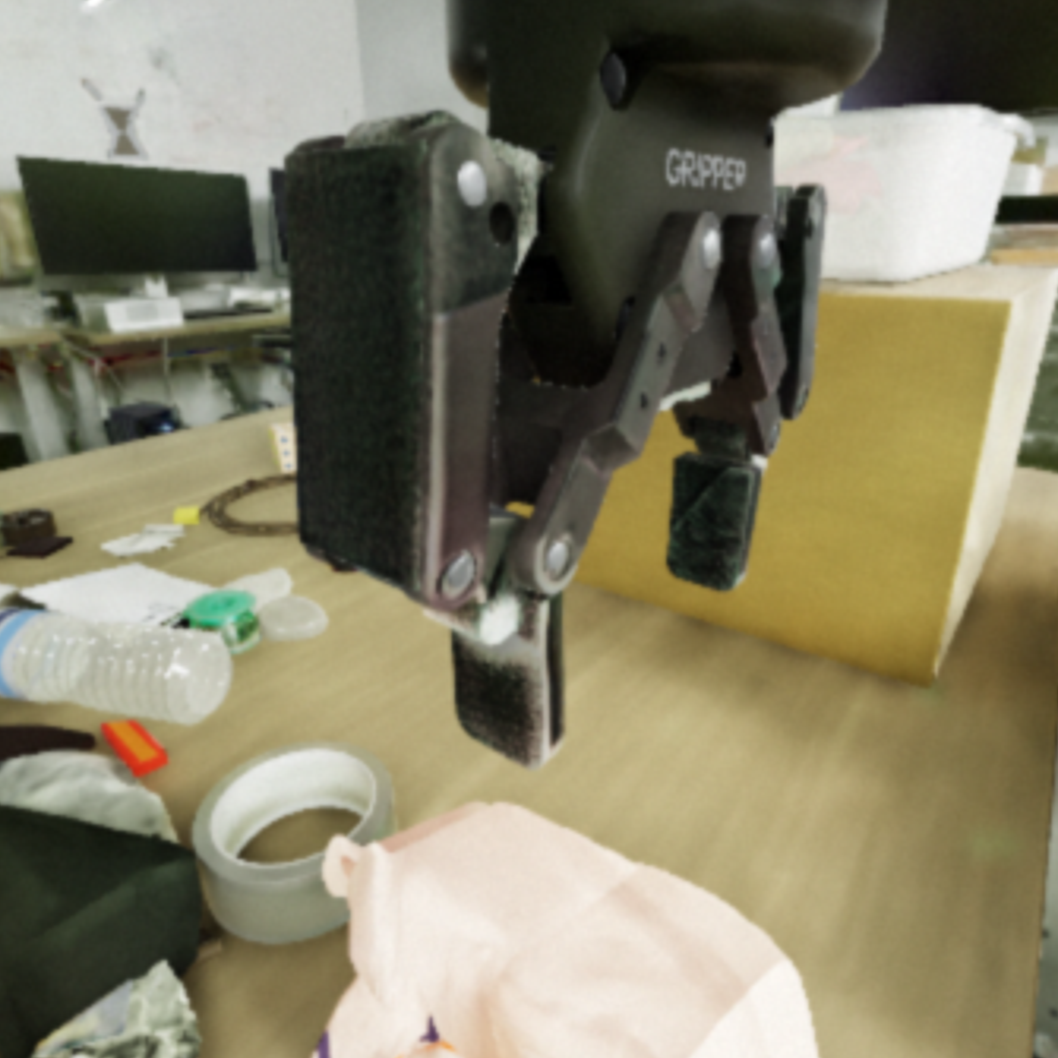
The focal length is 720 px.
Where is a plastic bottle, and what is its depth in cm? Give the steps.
Location: (175, 658)
Edges: (78, 703), (88, 622)
Apparent span = √((88 − 78)² + (703 − 622)²) = 82 px
Physical span ≈ 5.3 cm
Depth = focal length × physical span / apparent span = 720 × 5.3 / 82 = 46.5 cm
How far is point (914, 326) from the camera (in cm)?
43.5
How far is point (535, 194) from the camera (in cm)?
9.9
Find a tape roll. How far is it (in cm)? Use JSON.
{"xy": [282, 784], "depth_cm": 39.3}
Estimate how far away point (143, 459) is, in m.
1.05
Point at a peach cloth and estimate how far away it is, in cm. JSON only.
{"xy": [551, 1037], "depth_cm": 19.8}
